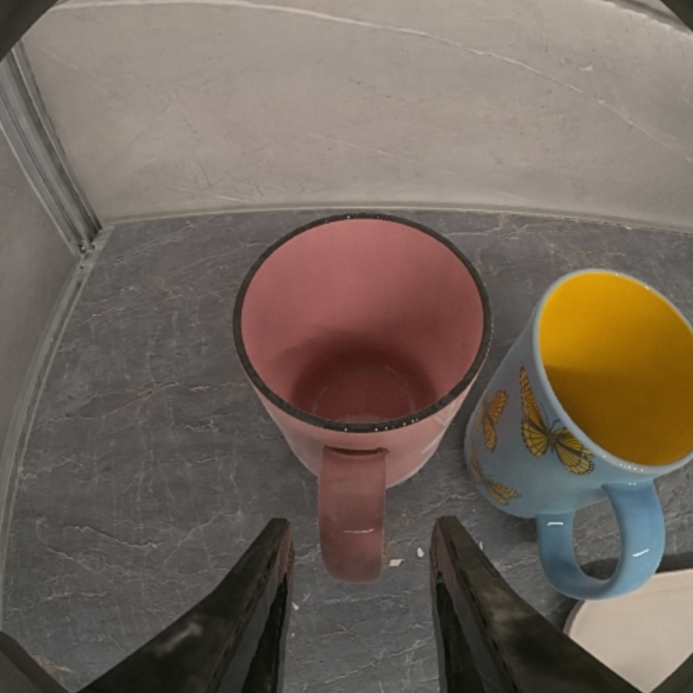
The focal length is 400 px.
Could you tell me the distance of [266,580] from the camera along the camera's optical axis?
68 mm

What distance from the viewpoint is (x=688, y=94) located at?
0.685 feet

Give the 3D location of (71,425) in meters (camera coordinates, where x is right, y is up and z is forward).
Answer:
(-0.197, -0.059, 0.234)

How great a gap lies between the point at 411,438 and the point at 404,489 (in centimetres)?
10.5

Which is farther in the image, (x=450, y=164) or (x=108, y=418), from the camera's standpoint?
(x=450, y=164)

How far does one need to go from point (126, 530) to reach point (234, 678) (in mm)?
204

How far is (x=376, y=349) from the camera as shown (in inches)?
9.08

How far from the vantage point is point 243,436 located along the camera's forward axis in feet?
0.756

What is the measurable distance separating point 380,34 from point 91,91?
0.255 metres

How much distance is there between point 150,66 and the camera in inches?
9.37

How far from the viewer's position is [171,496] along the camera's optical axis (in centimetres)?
21.1

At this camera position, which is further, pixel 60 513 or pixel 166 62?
pixel 166 62

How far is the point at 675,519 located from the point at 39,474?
1.419 ft

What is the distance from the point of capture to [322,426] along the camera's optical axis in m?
0.108

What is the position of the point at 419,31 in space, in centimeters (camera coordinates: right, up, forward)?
(4.9, 22.7, 21.9)

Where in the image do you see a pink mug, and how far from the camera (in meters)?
(326, 362), 0.230 meters

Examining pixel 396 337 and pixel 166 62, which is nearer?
pixel 396 337

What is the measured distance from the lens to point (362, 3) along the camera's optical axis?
0.666ft

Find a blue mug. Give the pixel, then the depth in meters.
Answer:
(614,347), 0.167 meters
